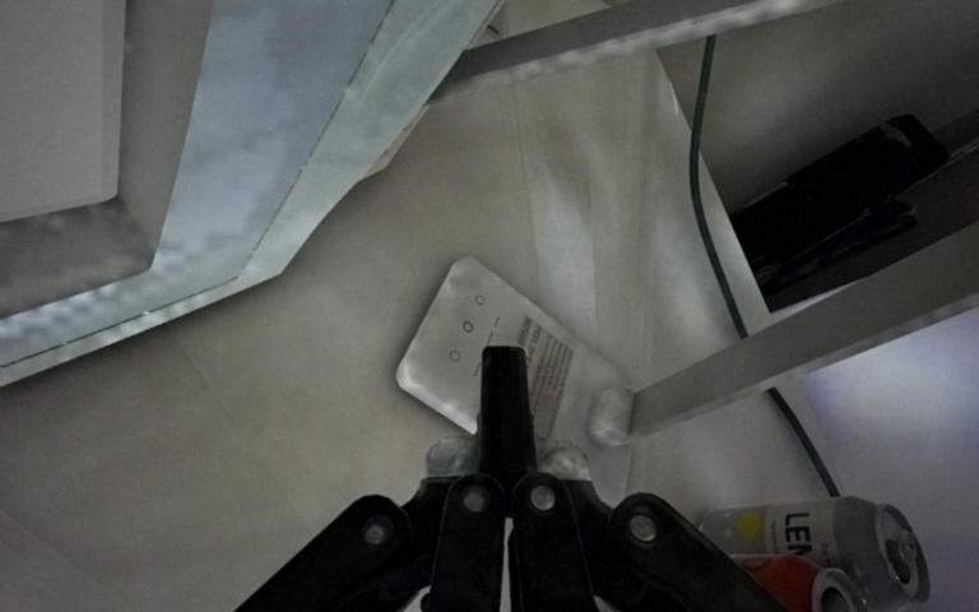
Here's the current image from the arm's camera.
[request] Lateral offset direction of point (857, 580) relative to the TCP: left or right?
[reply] Confirmed: right.
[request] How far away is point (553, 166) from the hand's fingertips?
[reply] Roughly 14.0 inches.
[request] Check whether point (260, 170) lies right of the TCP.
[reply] No
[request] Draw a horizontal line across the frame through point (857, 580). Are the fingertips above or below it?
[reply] The fingertips appear above point (857, 580) in the frame.
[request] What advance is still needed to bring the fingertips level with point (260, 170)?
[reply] Close to 1.8 inches.
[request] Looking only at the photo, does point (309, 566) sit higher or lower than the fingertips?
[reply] In the photo, point (309, 566) appears lower than the fingertips.
